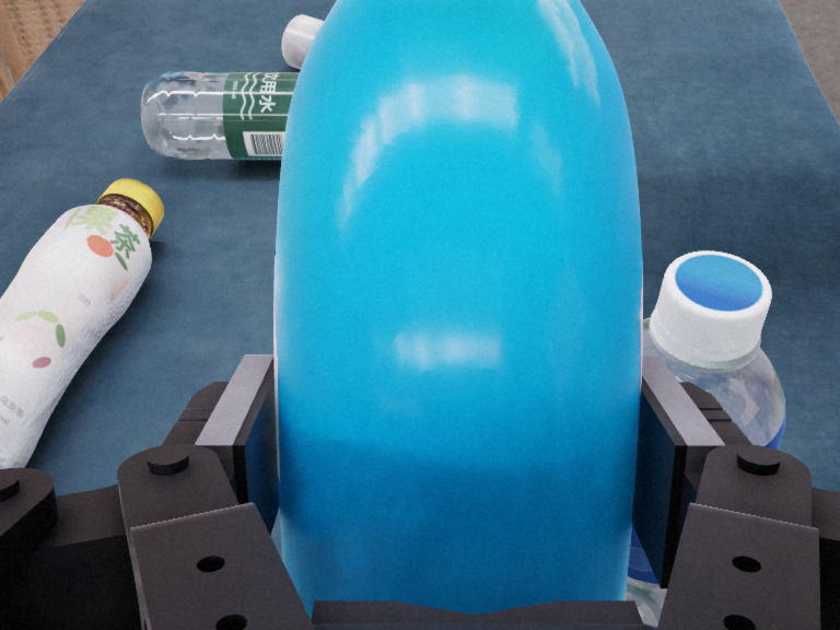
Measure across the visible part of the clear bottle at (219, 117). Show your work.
Real span ≈ 6.2 cm
Edges: (219, 158), (220, 73)
Apparent span = √((220 - 219)² + (158 - 73)²) = 85 px
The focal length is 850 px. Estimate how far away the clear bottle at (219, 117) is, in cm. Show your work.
Distance from the camera = focal length · real span / apparent span = 850 · 6.2 / 85 = 62.0 cm
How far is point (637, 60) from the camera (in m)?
0.769
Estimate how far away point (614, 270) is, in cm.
11.7
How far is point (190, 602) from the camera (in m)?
0.071
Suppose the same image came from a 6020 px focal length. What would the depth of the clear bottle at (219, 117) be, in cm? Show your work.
Distance from the camera = focal length · real span / apparent span = 6020 · 6.2 / 85 = 439.1 cm
